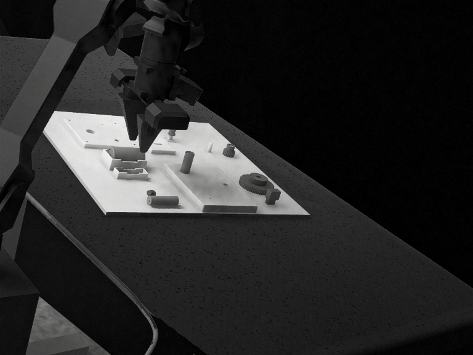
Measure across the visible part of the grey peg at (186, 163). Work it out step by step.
Real size ≈ 4.0 cm
Edges: (184, 173), (190, 151)
Apparent size = √((190 - 184)² + (173 - 151)²) = 23 px
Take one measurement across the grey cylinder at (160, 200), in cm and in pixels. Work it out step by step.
Real size ≈ 5.3 cm
Edges: (146, 200), (179, 200)
Apparent size = 179 - 146 = 33 px
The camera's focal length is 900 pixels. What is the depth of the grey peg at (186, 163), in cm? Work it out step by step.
Depth = focal length × real size / apparent size = 900 × 4.0 / 23 = 156.5 cm
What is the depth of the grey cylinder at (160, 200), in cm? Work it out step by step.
Depth = focal length × real size / apparent size = 900 × 5.3 / 33 = 144.5 cm
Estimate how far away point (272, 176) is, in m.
1.68
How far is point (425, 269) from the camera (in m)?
1.49
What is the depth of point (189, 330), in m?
1.12
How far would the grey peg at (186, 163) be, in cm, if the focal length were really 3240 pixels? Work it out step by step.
Depth = focal length × real size / apparent size = 3240 × 4.0 / 23 = 563.5 cm
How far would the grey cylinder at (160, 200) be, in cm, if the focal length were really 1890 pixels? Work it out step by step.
Depth = focal length × real size / apparent size = 1890 × 5.3 / 33 = 303.5 cm
